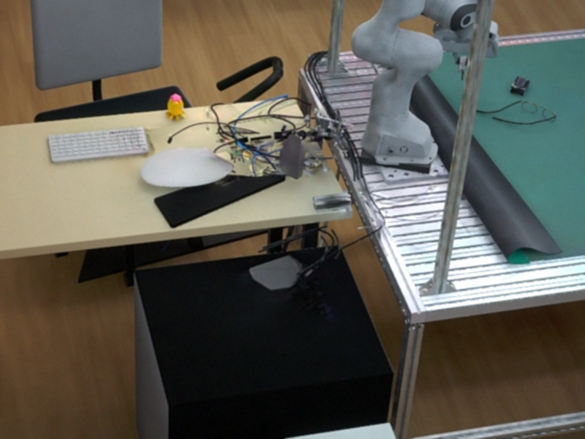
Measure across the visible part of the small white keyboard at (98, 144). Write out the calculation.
True span ≈ 28.0 cm
Edge pixels: (49, 149), (146, 140)
Span in the image = √((146 - 49)² + (149 - 140)²) = 97 px
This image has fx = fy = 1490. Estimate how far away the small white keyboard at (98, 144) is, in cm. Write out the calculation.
Distance from the camera = focal length × true span / span in the image = 1490 × 28.0 / 97 = 430.1 cm
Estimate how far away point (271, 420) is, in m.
3.822
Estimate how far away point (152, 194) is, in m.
4.186
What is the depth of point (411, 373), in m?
4.013
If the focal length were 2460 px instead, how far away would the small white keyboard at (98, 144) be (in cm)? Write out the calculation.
Distance from the camera = focal length × true span / span in the image = 2460 × 28.0 / 97 = 710.1 cm
